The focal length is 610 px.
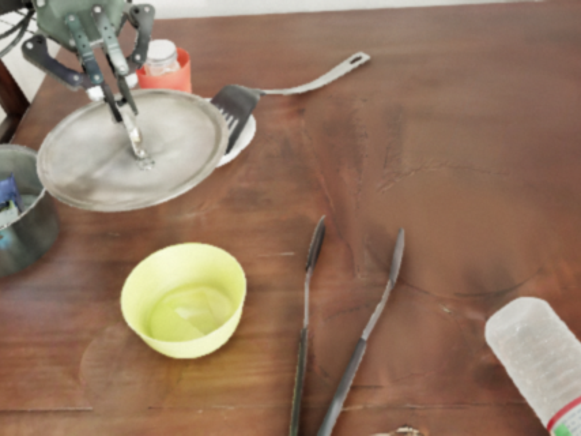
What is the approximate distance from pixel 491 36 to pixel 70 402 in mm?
804

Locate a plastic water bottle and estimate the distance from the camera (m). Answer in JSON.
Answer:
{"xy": [544, 357], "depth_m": 0.497}

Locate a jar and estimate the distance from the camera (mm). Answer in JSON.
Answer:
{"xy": [153, 70], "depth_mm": 788}

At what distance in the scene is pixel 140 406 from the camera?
550 millimetres

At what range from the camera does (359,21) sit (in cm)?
102.8

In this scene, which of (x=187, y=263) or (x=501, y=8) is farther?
(x=501, y=8)

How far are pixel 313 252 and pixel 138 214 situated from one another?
23.0cm

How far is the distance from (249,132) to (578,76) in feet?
1.582

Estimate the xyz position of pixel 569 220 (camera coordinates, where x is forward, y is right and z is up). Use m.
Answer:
(0.684, 0.309, -0.002)

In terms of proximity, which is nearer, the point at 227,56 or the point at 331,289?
the point at 331,289

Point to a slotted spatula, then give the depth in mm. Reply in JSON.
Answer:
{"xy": [240, 111], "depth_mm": 789}

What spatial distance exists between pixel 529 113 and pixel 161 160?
509 mm

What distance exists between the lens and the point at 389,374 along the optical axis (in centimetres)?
56.1

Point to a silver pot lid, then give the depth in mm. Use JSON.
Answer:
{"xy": [192, 131], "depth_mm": 622}

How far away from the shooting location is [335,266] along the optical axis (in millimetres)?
654

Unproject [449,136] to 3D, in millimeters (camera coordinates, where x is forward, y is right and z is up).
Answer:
(798, 207, 105)

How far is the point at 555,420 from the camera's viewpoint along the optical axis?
18.85 inches

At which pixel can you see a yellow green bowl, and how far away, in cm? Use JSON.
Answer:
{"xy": [193, 286], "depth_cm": 64.0}

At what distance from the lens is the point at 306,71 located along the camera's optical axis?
3.043ft

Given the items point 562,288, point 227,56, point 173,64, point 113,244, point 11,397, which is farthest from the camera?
point 227,56

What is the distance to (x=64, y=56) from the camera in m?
1.001

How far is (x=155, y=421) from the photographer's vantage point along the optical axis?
1.769 feet

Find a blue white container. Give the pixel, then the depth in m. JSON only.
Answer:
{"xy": [2, 192], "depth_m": 0.692}
